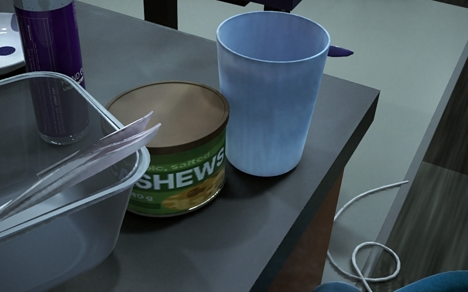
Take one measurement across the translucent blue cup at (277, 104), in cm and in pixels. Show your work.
Actual size ≈ 14.0 cm
Opposite edges: (271, 11), (283, 173)
Size in the image = √((283 - 271)² + (173 - 11)²) = 162 px
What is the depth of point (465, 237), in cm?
168.0
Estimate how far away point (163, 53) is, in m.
0.681
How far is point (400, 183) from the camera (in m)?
1.845
